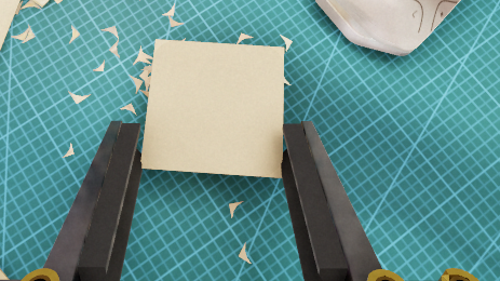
Determine whether the tan square card near (206,132) is wider than 3 centimetres.
yes
Estimate the camera's range to the white corner punch. I need it in centimeters. Roughly is fine. Write numbers in words.
twenty centimetres
What's the camera's distance to the tan square card near (206,132)? I need it in centimeters. Roughly is fine. Write numbers in words.
eighteen centimetres
